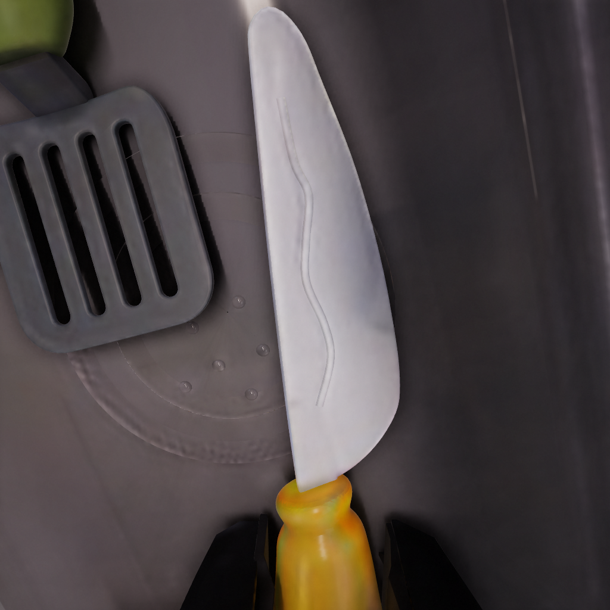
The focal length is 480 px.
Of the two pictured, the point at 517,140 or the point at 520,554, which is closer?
the point at 517,140

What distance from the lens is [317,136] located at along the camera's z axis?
7.3 centimetres

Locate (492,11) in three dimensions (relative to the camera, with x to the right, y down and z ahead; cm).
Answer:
(2.9, -4.5, 7.4)

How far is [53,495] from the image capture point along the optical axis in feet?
0.318

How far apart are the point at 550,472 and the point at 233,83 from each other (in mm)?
93

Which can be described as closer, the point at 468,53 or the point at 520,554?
the point at 468,53

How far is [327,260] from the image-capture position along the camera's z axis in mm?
76

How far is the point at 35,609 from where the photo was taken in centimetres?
10.4

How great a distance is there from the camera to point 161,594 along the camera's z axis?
104 mm

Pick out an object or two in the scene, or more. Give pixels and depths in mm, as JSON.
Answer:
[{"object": "spatula", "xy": [58, 110], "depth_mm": 74}, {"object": "utensil", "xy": [360, 356], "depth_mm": 80}]

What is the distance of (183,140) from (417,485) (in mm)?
78

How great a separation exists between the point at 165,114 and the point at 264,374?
1.87 inches

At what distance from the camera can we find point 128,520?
3.88 inches

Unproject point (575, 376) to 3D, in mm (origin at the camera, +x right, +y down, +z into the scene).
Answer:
(50, 13, 89)

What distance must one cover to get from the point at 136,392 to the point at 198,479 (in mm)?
22

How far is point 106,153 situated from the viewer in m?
0.074

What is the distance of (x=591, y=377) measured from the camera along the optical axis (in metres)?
0.088
